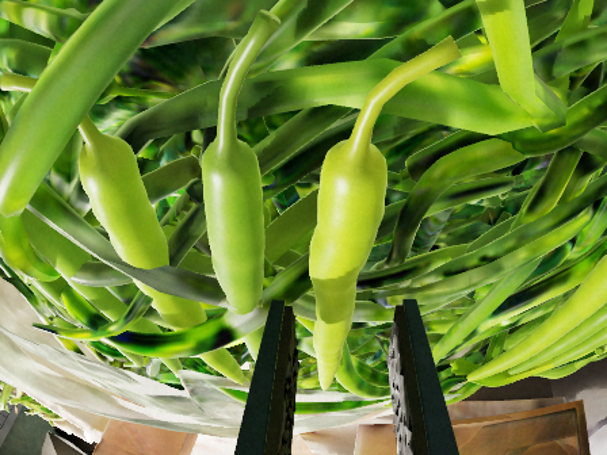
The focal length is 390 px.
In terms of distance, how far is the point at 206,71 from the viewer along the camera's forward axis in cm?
10.6

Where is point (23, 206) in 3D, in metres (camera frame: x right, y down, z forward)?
(-0.065, -0.002, 0.076)

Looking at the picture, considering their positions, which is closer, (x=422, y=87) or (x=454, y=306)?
(x=422, y=87)

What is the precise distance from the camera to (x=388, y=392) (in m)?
0.22

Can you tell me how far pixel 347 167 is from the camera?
0.221ft

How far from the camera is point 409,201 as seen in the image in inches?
4.35

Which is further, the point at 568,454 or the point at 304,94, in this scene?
the point at 568,454

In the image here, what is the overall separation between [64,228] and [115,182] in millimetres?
27

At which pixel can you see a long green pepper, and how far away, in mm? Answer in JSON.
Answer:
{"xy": [110, 186], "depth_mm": 72}

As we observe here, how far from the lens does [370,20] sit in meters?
0.09

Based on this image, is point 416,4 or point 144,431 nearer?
point 416,4

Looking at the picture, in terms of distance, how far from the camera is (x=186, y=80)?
0.392 feet

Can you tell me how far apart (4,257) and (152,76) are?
0.08 m

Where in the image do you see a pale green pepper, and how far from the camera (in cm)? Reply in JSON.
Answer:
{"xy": [348, 234], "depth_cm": 7.8}

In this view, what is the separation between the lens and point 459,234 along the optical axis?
21.3 cm

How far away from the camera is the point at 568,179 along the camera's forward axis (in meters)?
0.10

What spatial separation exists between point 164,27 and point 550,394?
1.938 ft

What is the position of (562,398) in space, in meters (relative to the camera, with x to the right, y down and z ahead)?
(0.338, 0.247, 0.418)

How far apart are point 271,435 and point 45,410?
0.72m
